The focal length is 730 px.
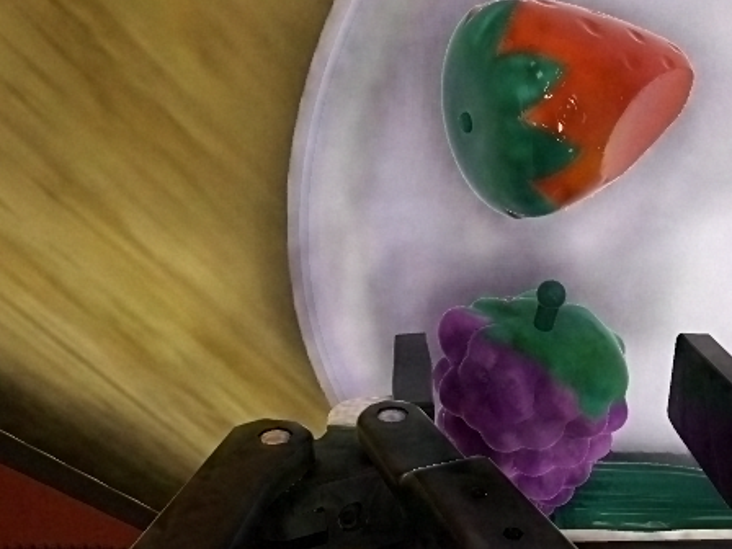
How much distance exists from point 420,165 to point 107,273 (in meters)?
0.091

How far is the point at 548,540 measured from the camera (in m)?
0.081

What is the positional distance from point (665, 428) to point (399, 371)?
0.117m

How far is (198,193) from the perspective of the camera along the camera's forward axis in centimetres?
19.2

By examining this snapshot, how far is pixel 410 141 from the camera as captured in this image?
17.9 centimetres

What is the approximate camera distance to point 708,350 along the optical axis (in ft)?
0.479

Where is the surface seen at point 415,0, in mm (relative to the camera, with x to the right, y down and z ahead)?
(11, -59, 162)

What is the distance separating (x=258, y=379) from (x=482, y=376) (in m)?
0.080

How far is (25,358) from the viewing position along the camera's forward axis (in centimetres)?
22.0

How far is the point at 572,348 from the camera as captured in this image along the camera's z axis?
164mm

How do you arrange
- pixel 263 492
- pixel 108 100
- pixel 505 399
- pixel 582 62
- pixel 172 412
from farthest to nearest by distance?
pixel 172 412 → pixel 108 100 → pixel 505 399 → pixel 582 62 → pixel 263 492

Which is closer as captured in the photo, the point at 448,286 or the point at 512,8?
the point at 512,8

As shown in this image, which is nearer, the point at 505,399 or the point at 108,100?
the point at 505,399

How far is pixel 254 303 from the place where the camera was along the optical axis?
0.678ft

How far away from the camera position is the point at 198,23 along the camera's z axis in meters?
0.172

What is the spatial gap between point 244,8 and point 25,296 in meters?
0.102

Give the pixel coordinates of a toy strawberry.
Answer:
(571, 115)

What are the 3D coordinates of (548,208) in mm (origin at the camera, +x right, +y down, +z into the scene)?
(36, -13, 144)
